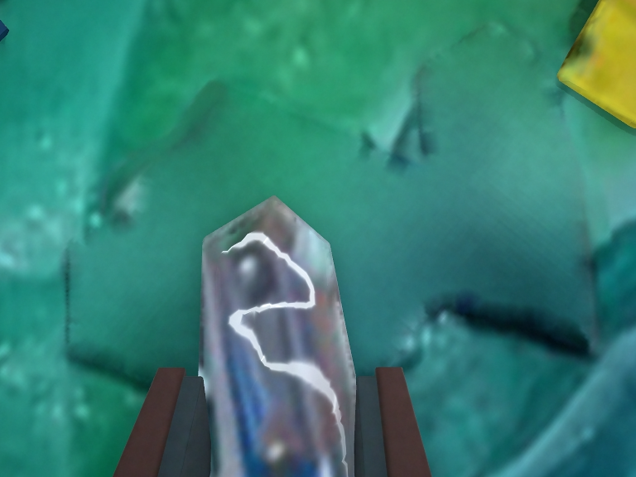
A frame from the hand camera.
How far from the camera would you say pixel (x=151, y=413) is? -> Pixel (x=151, y=413) appears at a camera distance of 93 millimeters.
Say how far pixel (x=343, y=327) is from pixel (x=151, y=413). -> The real-world distance between pixel (x=343, y=327) and pixel (x=151, y=413) is approximately 36 millimeters.
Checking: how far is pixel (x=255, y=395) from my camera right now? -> The range from the camera to pixel (x=255, y=395) is 109 millimeters.
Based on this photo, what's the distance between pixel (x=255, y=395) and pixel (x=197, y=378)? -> The estimated distance from pixel (x=197, y=378) to pixel (x=255, y=395) is 13 millimeters.
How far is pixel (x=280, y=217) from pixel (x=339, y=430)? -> distance from pixel (x=280, y=217) to pixel (x=339, y=430) is roughly 38 millimeters
